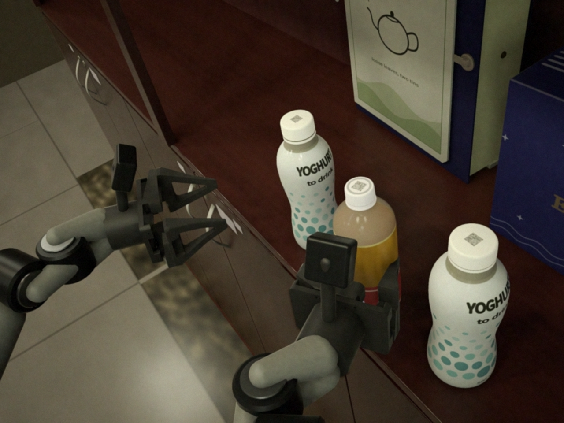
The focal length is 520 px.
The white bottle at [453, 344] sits 50 cm from the camera.
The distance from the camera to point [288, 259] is 72 cm.
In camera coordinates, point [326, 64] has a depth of 107 cm.
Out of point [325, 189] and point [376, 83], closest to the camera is point [325, 189].
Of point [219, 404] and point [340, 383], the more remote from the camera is point [219, 404].
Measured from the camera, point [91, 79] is 149 cm away.
